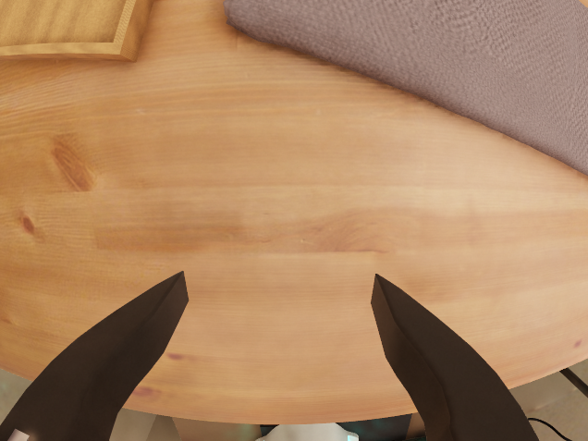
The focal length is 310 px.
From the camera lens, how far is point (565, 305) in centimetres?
24.4

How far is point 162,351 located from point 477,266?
23.7 cm

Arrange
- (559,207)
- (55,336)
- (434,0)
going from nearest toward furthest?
1. (434,0)
2. (559,207)
3. (55,336)

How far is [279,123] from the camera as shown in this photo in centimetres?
19.9

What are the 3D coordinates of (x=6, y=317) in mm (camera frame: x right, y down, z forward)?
(-322, 112, 235)

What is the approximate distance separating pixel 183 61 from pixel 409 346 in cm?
21.0

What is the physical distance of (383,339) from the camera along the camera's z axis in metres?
0.11

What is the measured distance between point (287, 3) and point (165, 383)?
1.036 feet

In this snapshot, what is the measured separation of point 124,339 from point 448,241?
22.2 centimetres

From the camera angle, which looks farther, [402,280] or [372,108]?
[402,280]

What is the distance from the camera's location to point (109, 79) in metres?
0.19

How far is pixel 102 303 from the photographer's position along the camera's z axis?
229mm

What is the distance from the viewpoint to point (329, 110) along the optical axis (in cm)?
19.8

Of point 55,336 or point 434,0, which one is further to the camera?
point 55,336

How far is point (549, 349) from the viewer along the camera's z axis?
25.8 centimetres

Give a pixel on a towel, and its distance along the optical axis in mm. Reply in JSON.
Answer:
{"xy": [483, 18], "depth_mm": 162}

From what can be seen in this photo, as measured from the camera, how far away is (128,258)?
219mm

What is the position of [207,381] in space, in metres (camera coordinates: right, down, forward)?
(-0.077, 0.144, 0.248)
